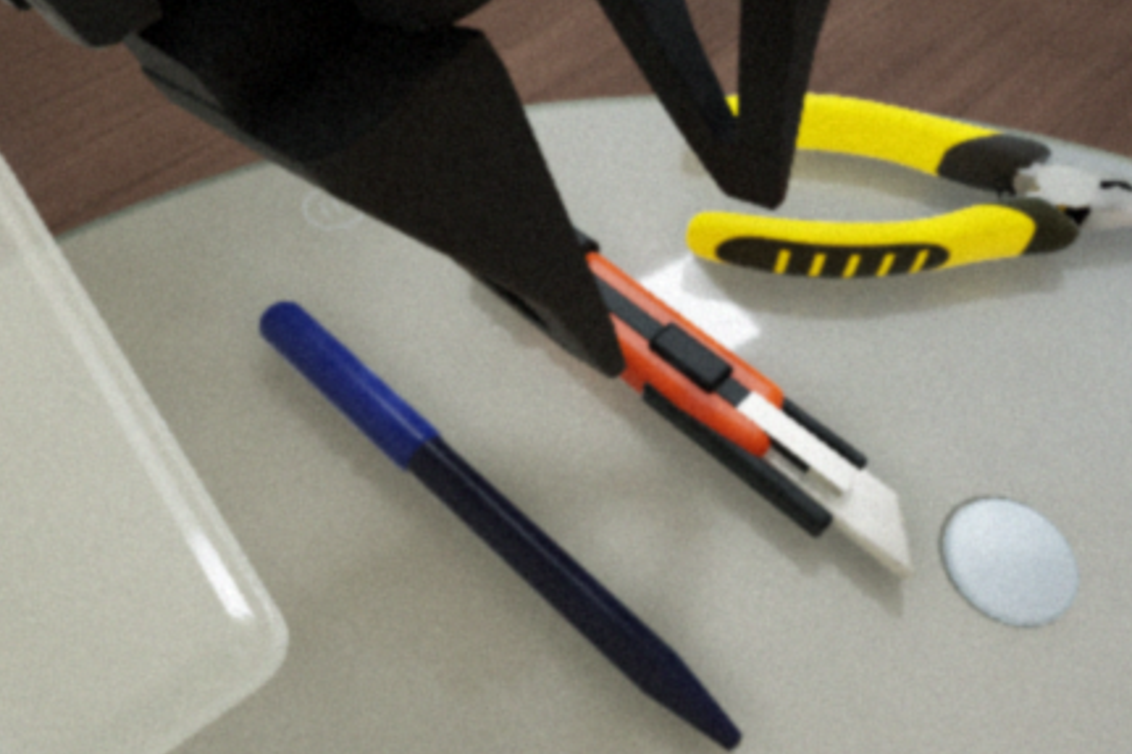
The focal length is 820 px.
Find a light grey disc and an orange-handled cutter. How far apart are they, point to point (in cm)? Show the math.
Light grey disc: at (1007, 560), depth ~ 17.3 cm
Orange-handled cutter: at (794, 461), depth ~ 17.4 cm
Difference across the image ~ 4.9 cm
Depth difference = 17.4 - 17.3 = 0.1 cm
Total distance = sqrt(difference across the image**2 + depth difference**2) = sqrt(4.9**2 + 0.1**2) = 4.9 cm
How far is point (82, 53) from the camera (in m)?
1.345
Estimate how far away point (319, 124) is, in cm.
7.8
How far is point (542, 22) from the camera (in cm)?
143.4
